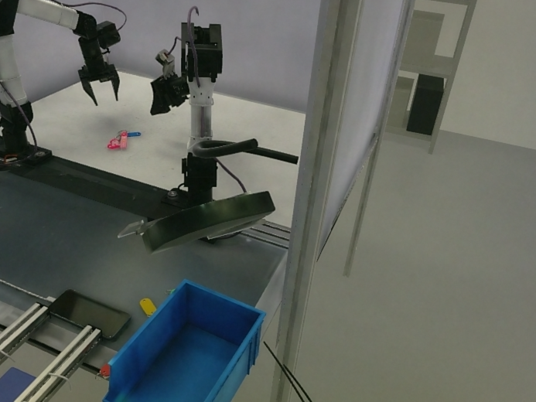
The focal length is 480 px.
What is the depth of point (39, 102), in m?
1.755
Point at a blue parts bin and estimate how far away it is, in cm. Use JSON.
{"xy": [191, 321], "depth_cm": 91.8}
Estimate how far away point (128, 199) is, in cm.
126.6
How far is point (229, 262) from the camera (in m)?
1.087
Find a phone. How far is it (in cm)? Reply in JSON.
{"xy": [113, 317], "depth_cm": 91.7}
